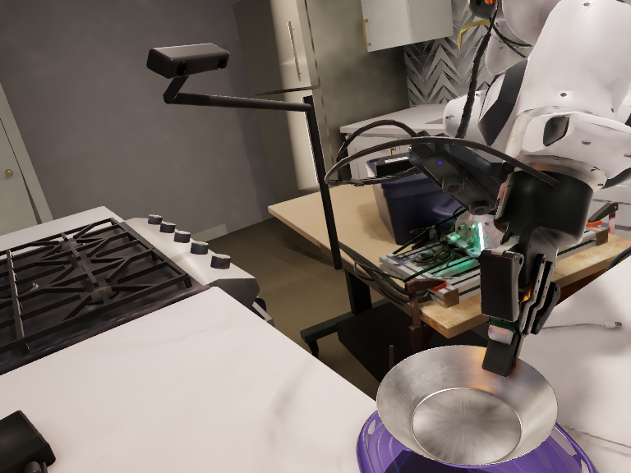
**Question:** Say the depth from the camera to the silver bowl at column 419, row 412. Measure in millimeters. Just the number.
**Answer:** 399

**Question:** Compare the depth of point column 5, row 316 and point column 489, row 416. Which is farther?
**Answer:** point column 5, row 316

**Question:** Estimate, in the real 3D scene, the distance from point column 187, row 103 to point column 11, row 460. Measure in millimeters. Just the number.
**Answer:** 562

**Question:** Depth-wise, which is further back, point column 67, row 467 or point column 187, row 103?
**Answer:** point column 187, row 103

